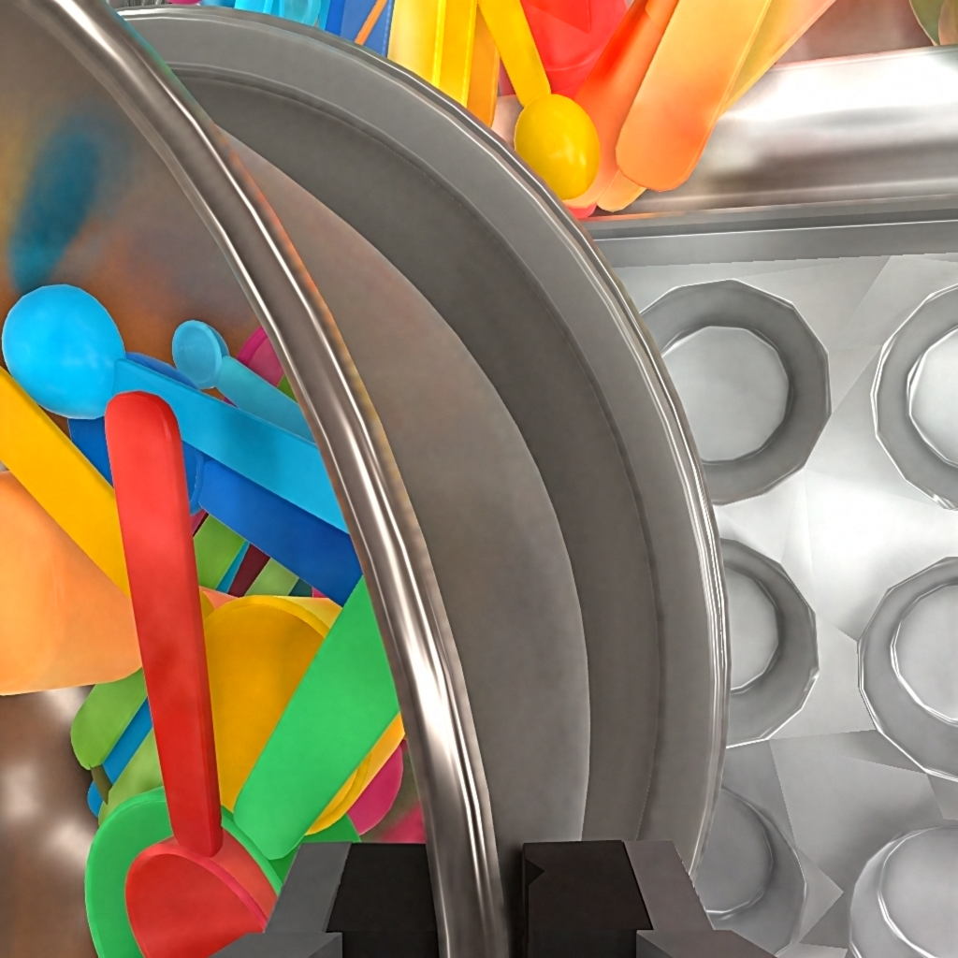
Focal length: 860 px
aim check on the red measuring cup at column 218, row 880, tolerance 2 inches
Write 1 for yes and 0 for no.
0
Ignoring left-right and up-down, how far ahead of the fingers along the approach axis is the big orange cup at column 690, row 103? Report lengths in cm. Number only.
13.3
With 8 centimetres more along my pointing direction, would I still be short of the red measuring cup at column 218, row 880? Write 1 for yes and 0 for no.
1
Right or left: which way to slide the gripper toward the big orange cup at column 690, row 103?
right
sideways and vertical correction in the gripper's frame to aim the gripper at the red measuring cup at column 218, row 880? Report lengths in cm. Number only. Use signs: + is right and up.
[-6.0, -5.7]
